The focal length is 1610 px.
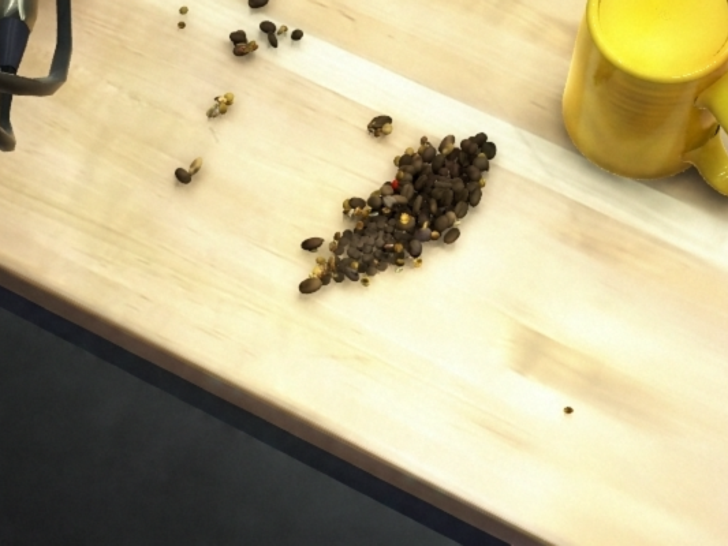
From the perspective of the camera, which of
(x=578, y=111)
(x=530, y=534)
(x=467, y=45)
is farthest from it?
(x=467, y=45)

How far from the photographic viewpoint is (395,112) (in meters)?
0.906

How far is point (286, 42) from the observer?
3.042 feet

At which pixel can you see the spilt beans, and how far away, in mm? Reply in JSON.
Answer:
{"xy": [372, 199], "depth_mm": 865}

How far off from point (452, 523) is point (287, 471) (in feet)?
3.082

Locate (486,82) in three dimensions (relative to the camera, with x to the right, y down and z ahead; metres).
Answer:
(0.070, -0.108, 0.912)

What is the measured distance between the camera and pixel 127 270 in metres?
0.870

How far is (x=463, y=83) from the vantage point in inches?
35.91

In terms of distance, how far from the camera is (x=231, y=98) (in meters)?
0.905

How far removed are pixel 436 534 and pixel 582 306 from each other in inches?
37.78

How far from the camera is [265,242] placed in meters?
0.875

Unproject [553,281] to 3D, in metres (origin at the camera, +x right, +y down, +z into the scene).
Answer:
(0.102, 0.005, 0.859)

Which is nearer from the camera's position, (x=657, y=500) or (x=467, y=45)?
(x=657, y=500)

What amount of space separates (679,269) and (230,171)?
9.93 inches

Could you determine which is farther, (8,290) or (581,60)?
(8,290)

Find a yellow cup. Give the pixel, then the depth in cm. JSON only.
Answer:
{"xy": [637, 119], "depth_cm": 82.8}

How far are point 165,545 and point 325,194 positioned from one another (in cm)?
97.9

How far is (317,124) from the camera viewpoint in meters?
0.904

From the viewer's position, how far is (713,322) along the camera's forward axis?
0.847m
